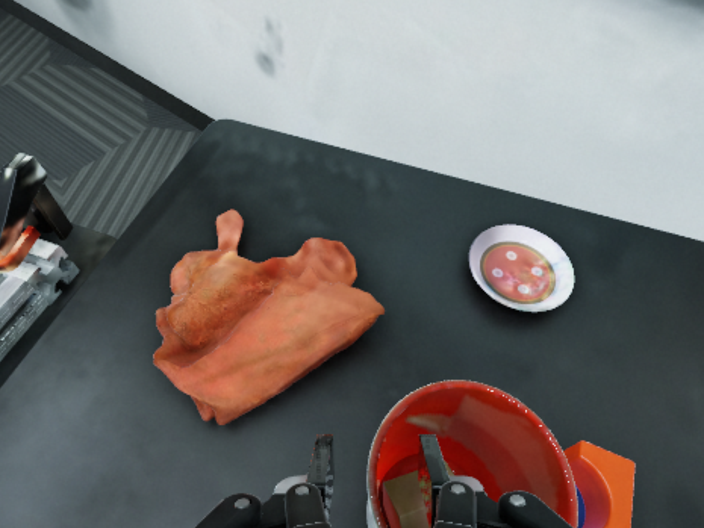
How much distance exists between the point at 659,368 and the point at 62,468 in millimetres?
426

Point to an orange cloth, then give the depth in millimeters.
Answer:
[229, 366], 310 millimeters

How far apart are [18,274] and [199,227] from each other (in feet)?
0.45

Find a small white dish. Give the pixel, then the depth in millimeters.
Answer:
(518, 276), 390 millimeters

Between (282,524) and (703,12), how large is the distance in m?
0.79

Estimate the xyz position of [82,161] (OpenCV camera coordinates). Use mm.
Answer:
(-928, -355, 1613)

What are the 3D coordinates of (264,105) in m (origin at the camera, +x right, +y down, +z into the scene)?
(-0.257, -0.468, 1.365)

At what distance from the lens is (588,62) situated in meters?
0.73

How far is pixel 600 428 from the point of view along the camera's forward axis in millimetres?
323

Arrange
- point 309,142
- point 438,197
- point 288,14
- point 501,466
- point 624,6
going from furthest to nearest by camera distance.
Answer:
1. point 288,14
2. point 624,6
3. point 309,142
4. point 438,197
5. point 501,466

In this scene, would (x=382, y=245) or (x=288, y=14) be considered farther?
(x=288, y=14)

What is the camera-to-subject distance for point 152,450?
0.987ft

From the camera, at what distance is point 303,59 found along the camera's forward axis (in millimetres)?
1138

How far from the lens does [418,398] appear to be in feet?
0.71

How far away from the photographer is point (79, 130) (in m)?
1.70

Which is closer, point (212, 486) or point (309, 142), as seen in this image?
point (212, 486)

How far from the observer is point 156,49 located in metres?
1.54

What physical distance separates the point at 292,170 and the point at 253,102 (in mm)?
1040

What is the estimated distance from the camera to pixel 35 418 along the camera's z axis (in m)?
0.31
